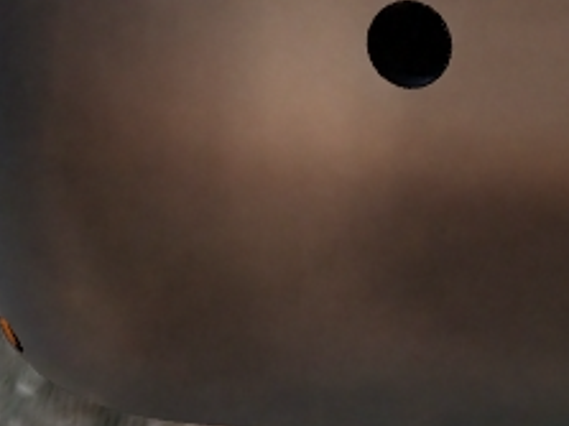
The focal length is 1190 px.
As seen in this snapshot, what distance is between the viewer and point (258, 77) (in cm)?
12.0

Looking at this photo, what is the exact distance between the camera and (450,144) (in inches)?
4.56

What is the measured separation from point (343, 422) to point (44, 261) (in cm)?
4.2

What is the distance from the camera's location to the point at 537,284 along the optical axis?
122 mm

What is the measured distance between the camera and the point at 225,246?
0.434 feet

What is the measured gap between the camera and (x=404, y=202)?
12.1cm

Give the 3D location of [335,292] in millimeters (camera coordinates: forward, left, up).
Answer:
(132, -6, -9)

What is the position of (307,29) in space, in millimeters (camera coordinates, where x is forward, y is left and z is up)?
(117, -2, 18)

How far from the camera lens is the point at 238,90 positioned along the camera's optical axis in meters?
0.122

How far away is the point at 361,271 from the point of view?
0.129 metres

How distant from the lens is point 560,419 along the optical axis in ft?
0.454

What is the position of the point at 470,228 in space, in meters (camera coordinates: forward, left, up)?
(0.120, -0.019, -0.001)

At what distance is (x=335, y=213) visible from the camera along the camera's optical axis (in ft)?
0.408
